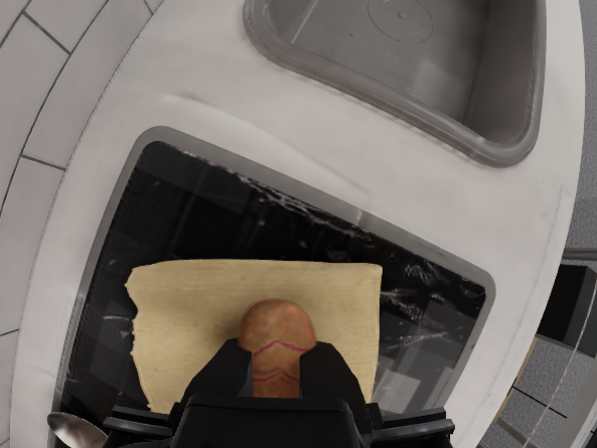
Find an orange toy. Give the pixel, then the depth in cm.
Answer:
(265, 335), 10.1 cm

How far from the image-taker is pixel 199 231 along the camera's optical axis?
13.6 centimetres

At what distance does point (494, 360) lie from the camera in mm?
145

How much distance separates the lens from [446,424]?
7.2 centimetres

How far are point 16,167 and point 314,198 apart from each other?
0.445 feet

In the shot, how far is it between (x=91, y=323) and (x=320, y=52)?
0.226m

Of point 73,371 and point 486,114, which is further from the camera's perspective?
point 486,114

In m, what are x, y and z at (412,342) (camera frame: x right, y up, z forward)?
(0.054, -0.055, 0.139)

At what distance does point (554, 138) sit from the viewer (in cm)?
15.4

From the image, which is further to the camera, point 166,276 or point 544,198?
point 544,198

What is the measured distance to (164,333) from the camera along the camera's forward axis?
0.127 m

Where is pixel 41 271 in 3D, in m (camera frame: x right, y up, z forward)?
(-0.138, -0.025, 0.135)

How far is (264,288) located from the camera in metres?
0.130

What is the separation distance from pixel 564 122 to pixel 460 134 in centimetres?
9.7

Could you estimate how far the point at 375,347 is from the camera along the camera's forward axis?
0.132 metres

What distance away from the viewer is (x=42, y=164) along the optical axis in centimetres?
11.9

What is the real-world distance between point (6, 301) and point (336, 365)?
6.56 inches

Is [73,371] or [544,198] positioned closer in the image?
[73,371]
